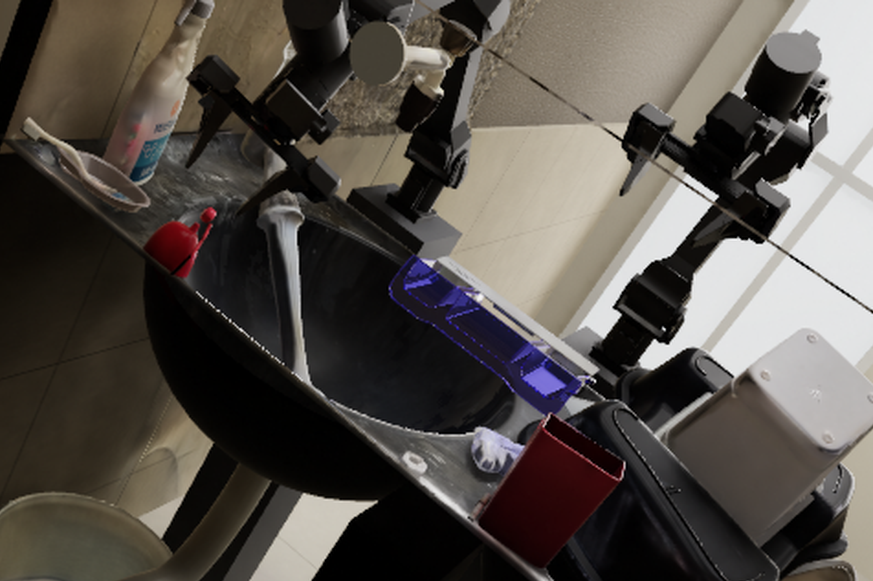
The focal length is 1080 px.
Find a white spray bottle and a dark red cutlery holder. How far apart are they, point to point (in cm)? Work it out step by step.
White spray bottle: pixel (145, 142), depth ≈ 119.2 cm
Dark red cutlery holder: pixel (549, 493), depth ≈ 96.9 cm
Gap across the image ≈ 54.6 cm
Depth gap = 119.2 - 96.9 = 22.3 cm
Total distance = √(gap across the image² + depth gap²) = √(54.6² + 22.3²) = 59.0 cm
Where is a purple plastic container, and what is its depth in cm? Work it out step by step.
Pixel: (426, 288)
Edges: (403, 265), (574, 393)
Span in pixels = √((574 - 403)² + (393 - 265)²) = 214 px
Physical span ≈ 26.3 cm
Distance = focal length × physical span / span in pixels = 1080 × 26.3 / 214 = 132.7 cm
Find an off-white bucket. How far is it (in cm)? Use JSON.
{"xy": [70, 539], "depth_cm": 174.5}
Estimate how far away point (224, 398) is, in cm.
109.5
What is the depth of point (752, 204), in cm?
109.1
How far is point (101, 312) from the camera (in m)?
1.52
